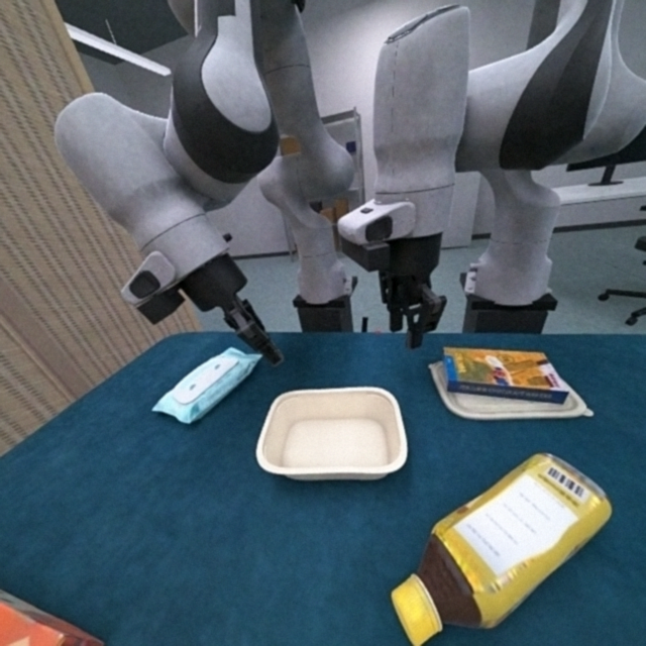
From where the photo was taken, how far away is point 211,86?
207 mm

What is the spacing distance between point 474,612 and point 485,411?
9.57 inches

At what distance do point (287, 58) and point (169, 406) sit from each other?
0.701m

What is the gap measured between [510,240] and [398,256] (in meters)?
0.411

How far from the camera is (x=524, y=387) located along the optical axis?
0.357 m

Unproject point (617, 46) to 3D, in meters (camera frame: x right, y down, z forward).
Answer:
(0.450, -0.422, 0.376)

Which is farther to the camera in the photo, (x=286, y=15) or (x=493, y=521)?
(x=286, y=15)

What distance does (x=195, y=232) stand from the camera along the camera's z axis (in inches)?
10.80

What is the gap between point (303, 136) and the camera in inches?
21.48

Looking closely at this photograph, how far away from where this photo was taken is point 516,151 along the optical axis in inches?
9.59

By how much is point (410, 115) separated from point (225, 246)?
23.5 cm

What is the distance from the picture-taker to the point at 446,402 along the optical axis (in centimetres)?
38.6

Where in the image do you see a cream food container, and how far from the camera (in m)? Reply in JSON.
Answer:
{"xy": [374, 436], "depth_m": 0.359}

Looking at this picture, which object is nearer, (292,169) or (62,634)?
(62,634)

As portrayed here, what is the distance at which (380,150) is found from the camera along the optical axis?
9.98 inches

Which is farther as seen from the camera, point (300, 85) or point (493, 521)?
point (300, 85)

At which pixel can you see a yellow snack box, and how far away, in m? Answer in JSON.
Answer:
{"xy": [534, 377], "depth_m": 0.370}

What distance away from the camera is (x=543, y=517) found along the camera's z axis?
0.208 meters

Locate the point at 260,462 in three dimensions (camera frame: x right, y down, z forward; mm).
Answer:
(-75, 169, 297)

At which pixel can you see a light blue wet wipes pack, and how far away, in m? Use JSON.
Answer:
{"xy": [234, 365], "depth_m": 0.503}

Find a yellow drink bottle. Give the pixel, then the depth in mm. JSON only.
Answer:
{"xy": [531, 502], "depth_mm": 218}
